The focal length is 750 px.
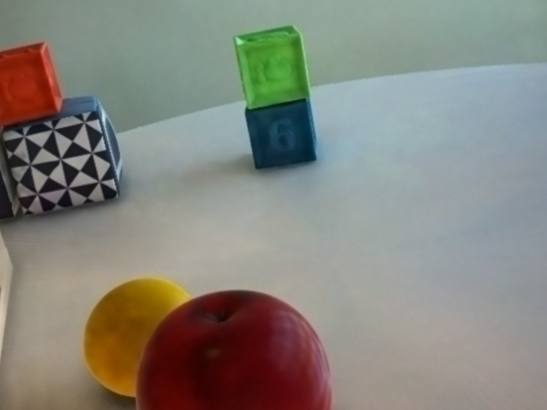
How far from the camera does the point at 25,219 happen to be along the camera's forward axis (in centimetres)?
64.4

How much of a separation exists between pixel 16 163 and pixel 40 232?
66 mm

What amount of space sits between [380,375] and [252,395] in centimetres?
11.4

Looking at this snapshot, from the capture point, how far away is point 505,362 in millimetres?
352

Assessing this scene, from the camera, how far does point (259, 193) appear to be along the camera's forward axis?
1.984ft

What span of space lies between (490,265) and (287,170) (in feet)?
0.80

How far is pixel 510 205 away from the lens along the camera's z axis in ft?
1.66

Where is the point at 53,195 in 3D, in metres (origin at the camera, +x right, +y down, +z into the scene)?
(-0.189, -0.009, 0.639)

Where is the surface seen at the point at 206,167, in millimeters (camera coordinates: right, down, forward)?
(-61, -35, 689)

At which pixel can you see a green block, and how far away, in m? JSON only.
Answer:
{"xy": [262, 52], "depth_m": 0.615}

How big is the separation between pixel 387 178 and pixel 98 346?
301 mm

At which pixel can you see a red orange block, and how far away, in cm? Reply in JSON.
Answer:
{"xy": [20, 99], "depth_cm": 61.4}

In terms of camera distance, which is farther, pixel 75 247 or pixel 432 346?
pixel 75 247

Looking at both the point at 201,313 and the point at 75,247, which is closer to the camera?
the point at 201,313

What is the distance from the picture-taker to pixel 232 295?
29.4 centimetres

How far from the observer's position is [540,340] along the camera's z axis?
0.36 metres

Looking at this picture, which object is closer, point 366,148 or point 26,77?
point 26,77

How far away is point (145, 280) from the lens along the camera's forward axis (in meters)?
0.37

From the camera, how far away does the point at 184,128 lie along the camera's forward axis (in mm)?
828
